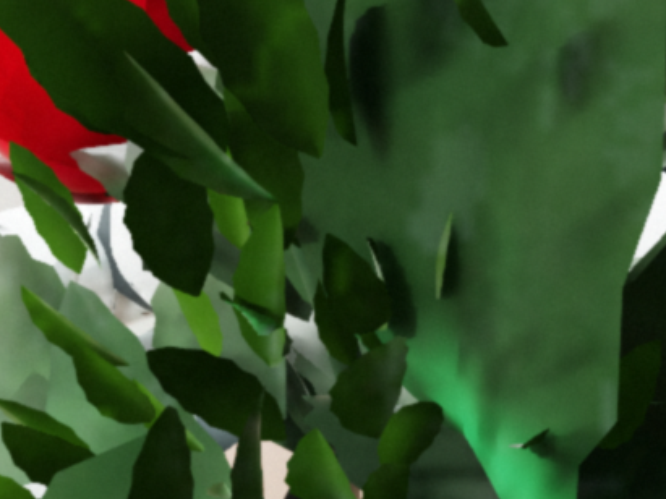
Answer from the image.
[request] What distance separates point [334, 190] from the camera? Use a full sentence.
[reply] Point [334, 190] is at a depth of 3.0 inches.
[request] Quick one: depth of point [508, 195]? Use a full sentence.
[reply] The camera is separated from point [508, 195] by 2.3 inches.
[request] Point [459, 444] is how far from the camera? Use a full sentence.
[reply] The distance between the lens and point [459, 444] is 3.6 inches.
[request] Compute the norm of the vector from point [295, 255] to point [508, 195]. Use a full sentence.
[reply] Going straight from point [295, 255] to point [508, 195] covers 2.2 inches.
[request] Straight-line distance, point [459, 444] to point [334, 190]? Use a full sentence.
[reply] A straight line from point [459, 444] to point [334, 190] would be 1.2 inches long.
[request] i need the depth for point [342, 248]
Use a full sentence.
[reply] In this image, the depth of point [342, 248] is roughly 2.6 inches.
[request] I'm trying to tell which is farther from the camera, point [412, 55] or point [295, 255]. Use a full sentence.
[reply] Of point [412, 55] and point [295, 255], the more remote from the camera is point [295, 255].
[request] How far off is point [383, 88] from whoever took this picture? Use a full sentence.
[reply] The distance from the camera to point [383, 88] is 2.6 inches.
